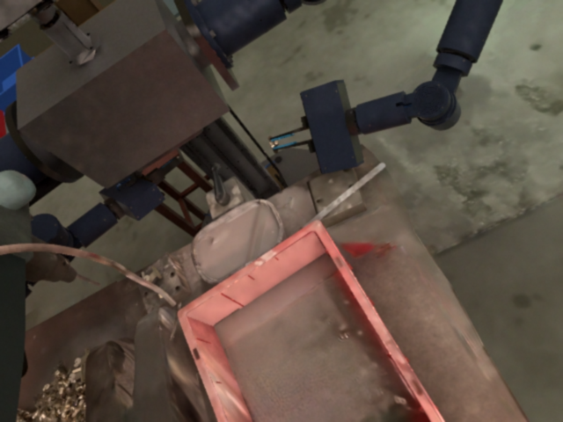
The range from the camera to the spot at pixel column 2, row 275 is 53.1 cm.
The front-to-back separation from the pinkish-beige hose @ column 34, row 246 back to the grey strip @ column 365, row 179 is 35.1 cm.
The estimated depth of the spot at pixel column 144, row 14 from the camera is 72.4 cm.
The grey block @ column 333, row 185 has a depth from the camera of 90.6 cm.
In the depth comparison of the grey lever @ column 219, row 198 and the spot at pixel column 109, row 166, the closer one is the spot at pixel column 109, row 166.
